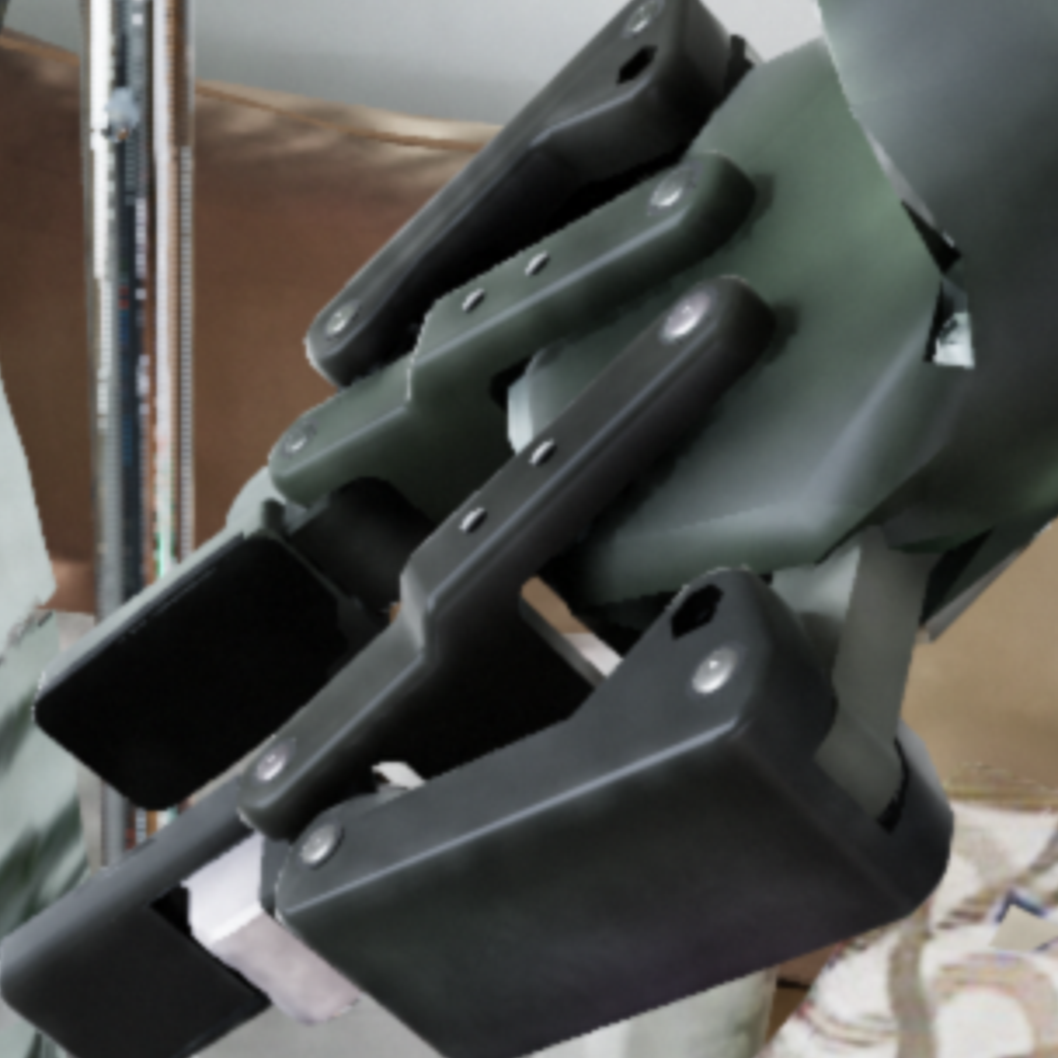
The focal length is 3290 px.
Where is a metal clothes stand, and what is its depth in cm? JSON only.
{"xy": [133, 530], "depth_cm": 79.7}
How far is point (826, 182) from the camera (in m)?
0.32
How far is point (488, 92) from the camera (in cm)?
211.4
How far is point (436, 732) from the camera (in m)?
0.31
